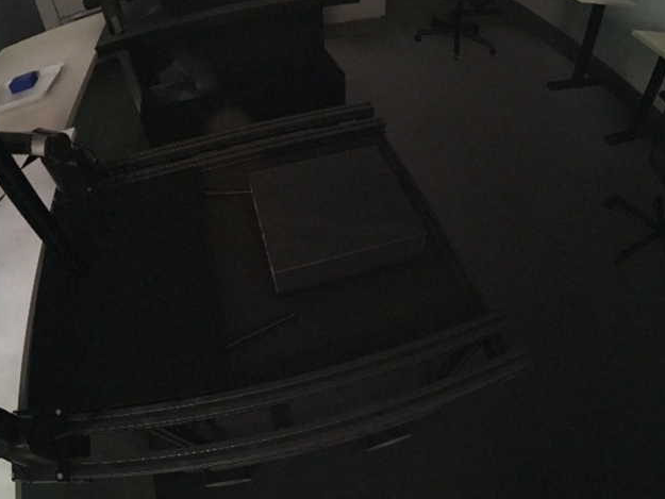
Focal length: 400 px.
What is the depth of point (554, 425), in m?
0.984
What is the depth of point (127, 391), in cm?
53.5
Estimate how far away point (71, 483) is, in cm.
102.7
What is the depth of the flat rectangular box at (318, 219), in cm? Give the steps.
Actual span ≈ 25.9 cm
Edges: (262, 234), (407, 197)
Span in pixels = sqrt((407 - 262)^2 + (234 - 197)^2) = 150 px
Distance from the camera = focal length * actual span / span in pixels = 400 * 25.9 / 150 = 69.1 cm
